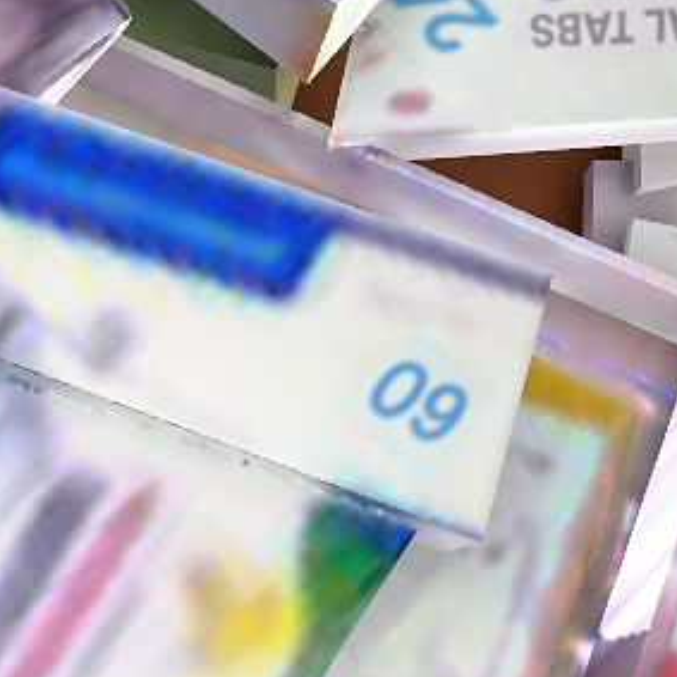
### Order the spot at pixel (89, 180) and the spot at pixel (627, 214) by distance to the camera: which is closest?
The spot at pixel (89, 180)

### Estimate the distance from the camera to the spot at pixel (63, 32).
22.0 cm

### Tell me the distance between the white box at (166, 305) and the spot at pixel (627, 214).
12.5 cm

